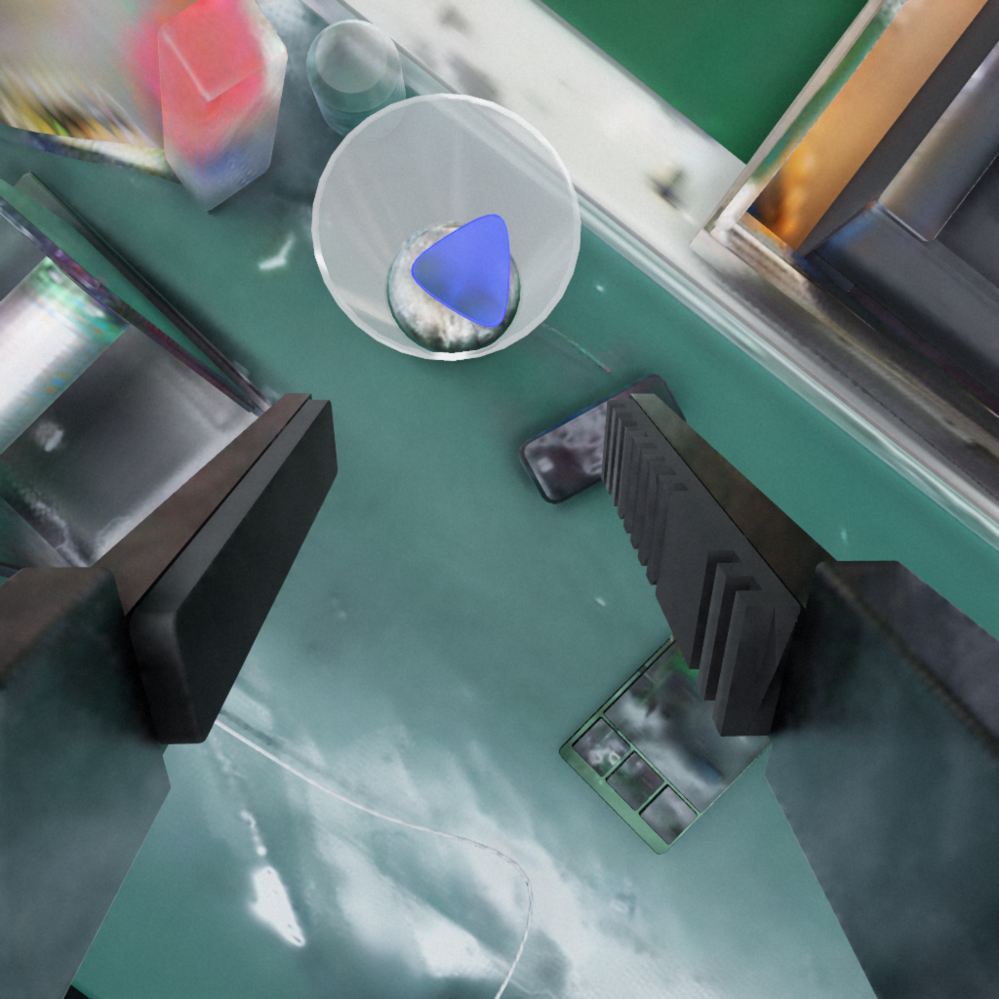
<question>how far from the blue pry pick seen at (472, 273) are the gripper tips right now
Round it.</question>
<answer>The gap between the jaw tips and the blue pry pick seen at (472, 273) is about 15 cm.</answer>
<question>Move the end effector until it points at the translucent container seen at (491, 167) — how far in each direction, sideways and vertical? Round it.</question>
<answer>To center the translucent container seen at (491, 167) on the tool axis, the gripper moves 1 cm right and 4 cm up.</answer>
<question>you're the gripper. is the red block seen at (240, 55) less than 33 cm from your fingertips? Answer yes or no.</question>
<answer>yes</answer>
<question>Along the gripper's pointing direction, how far is the fingertip plane from point (699, 793)? Round it.</question>
<answer>Along where the gripper points, the separation between its tips and point (699, 793) is 8 cm.</answer>
<question>how much to move the arm left or right and up or down so it lines up with point (88, 100)
Round it.</question>
<answer>Lining the jaws up with point (88, 100) requires a translation of 13 cm left and 6 cm up.</answer>
<question>Tell me how much farther the gripper must advance to line up with the translucent container seen at (491, 167). Round it.</question>
<answer>Looking down the gripper's axis, the fingertips are behind the translucent container seen at (491, 167) by 14 cm.</answer>
<question>Point (699, 793) relative to the end effector axis, up/down, as seen from the wrist camera? Round it.</question>
<answer>The vertical component of point (699, 793)'s offset from the gripper axis, in the wrist image, is 17 cm down.</answer>
